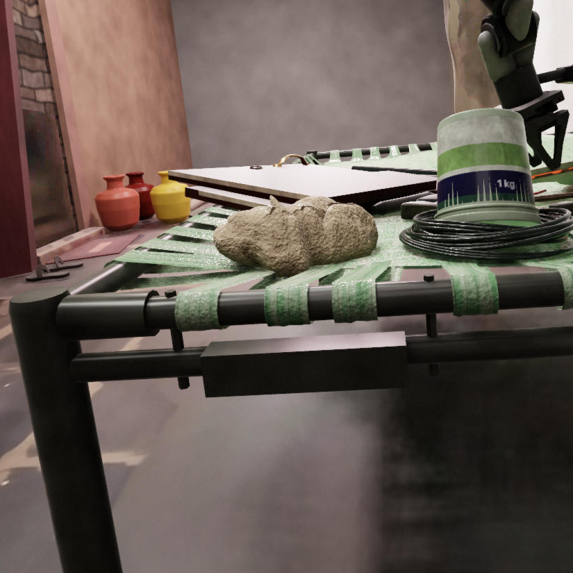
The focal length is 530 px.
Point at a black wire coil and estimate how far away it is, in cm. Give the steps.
Position in the image: (442, 239)
Endpoints: (398, 235), (571, 233)
Apparent size = √((571 - 398)² + (235 - 233)²) = 173 px
Real size ≈ 17.7 cm
Distance = focal length · real size / apparent size = 530 · 17.7 / 173 = 54.2 cm
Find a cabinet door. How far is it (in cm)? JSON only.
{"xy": [369, 187], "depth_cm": 85.7}
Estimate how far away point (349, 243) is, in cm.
54.1
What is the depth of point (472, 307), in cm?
36.6
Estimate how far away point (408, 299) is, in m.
0.370
